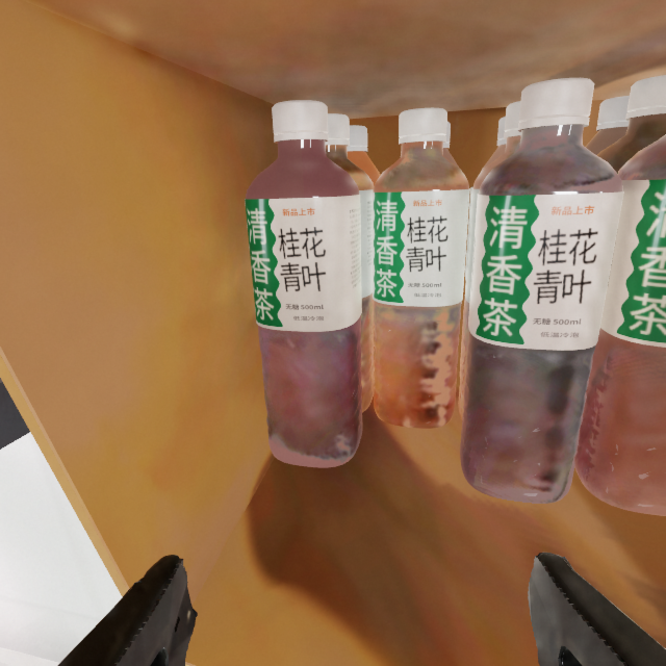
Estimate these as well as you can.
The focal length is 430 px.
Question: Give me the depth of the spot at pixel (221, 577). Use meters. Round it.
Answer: 0.21 m.

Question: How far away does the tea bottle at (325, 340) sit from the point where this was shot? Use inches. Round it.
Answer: 9 in.

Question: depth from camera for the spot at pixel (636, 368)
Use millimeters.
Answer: 193 mm.

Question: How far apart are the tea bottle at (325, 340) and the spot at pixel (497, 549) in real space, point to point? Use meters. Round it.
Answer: 0.14 m.

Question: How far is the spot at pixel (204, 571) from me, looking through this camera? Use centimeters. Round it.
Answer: 21 cm.

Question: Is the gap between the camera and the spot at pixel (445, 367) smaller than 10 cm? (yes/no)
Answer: No.

